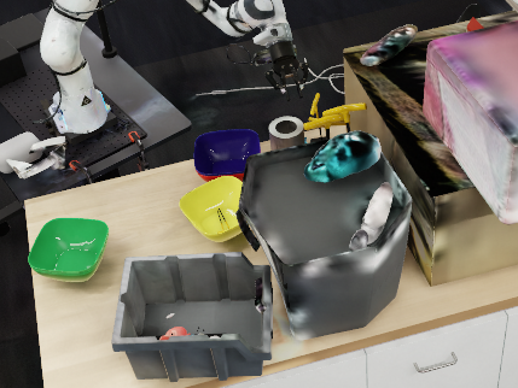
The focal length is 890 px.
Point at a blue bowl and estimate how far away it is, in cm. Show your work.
Location: (222, 157)
Edge pixels: (193, 155), (260, 149)
Size in pixels = √((260 − 193)² + (155 − 149)²) = 67 px
Actual size ≈ 20.0 cm
Depth = focal length × actual size / size in pixels = 890 × 20.0 / 67 = 265.7 cm
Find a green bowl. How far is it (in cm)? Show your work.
Location: (85, 239)
Edge pixels: (32, 245), (103, 245)
Size in pixels = 103 − 32 = 71 px
Actual size ≈ 19.2 cm
Depth = focal length × actual size / size in pixels = 890 × 19.2 / 71 = 240.7 cm
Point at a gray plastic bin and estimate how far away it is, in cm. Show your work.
Location: (190, 283)
Edge pixels: (115, 319), (272, 315)
Size in pixels = √((272 − 115)² + (319 − 315)²) = 157 px
Actual size ≈ 37.0 cm
Depth = focal length × actual size / size in pixels = 890 × 37.0 / 157 = 209.7 cm
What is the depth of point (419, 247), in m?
2.264
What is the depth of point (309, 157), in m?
2.288
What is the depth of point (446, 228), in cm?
212.6
